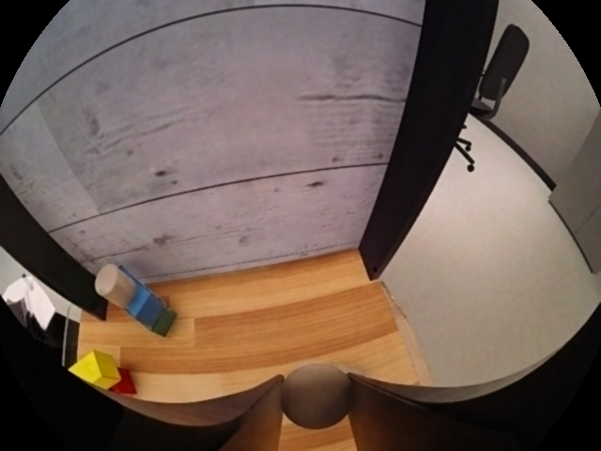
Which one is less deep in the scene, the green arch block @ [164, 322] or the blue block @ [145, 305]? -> Of the green arch block @ [164, 322] and the blue block @ [145, 305], nearest the camera position is the blue block.
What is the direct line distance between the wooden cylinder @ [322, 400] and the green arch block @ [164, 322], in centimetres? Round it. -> From the wooden cylinder @ [322, 400] to the green arch block @ [164, 322] it is 19 centimetres.
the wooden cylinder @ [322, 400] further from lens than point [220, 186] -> nope
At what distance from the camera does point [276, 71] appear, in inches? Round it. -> The camera sees point [276, 71] at a depth of 4 inches.
